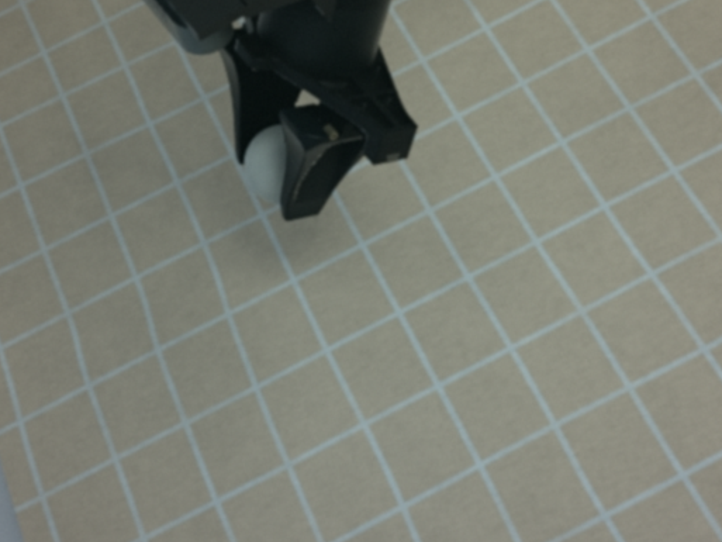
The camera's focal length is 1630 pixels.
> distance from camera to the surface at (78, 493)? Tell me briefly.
The depth is 82.9 cm.
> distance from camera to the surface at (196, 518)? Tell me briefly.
The depth is 80.5 cm.
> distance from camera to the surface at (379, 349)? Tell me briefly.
The depth is 83.1 cm.
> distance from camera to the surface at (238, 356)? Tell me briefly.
The depth is 84.9 cm.
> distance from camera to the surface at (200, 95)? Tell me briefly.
The depth is 95.2 cm.
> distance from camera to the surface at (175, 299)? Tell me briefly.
The depth is 87.9 cm.
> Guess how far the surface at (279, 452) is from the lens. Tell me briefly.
Roughly 81.3 cm.
